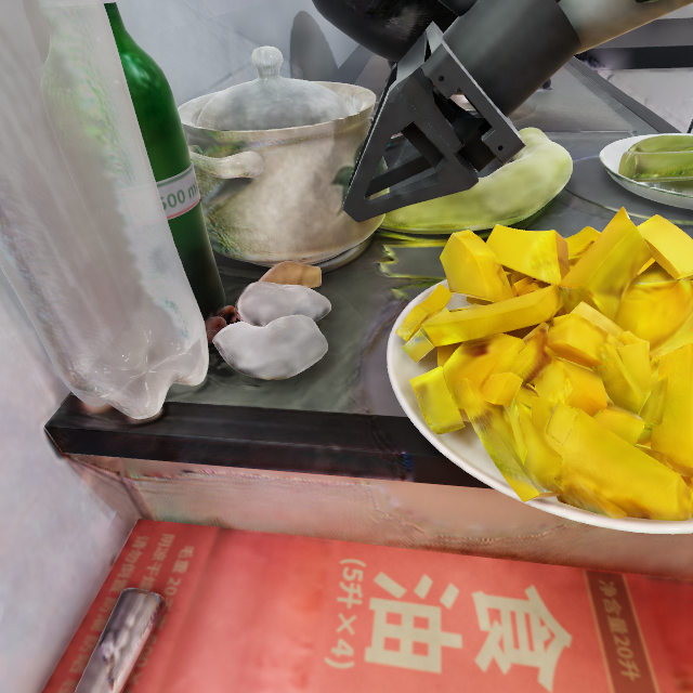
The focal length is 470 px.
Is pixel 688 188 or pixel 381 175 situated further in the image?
pixel 688 188

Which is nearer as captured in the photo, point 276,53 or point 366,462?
point 366,462

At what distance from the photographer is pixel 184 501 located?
385 mm

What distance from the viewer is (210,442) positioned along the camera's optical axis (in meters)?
0.265

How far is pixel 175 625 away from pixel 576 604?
26.8 centimetres

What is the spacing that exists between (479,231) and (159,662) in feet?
1.381

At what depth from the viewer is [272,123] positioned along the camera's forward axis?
0.329 m

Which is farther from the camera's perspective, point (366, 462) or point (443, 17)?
point (443, 17)

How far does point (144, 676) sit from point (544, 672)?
246mm

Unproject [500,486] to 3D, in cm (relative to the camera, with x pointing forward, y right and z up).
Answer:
(19.2, 6.4, -5.8)

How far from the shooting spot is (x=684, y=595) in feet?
1.032

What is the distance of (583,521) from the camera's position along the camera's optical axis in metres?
0.180

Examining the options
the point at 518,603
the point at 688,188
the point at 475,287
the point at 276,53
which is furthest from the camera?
the point at 688,188

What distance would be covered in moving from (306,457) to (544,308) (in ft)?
0.481

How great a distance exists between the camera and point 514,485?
0.186 m

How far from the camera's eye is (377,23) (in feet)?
2.020

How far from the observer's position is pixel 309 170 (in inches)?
13.24

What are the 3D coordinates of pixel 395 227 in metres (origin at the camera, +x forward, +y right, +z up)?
(0.432, 0.046, 0.110)

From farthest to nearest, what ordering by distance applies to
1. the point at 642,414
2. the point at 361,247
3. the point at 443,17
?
the point at 443,17 → the point at 361,247 → the point at 642,414

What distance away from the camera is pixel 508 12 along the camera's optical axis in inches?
8.72

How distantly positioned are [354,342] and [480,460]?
13.3cm

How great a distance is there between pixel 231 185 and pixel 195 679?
32.7 centimetres

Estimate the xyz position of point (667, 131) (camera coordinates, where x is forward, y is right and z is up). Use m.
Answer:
(0.642, 0.441, 0.296)
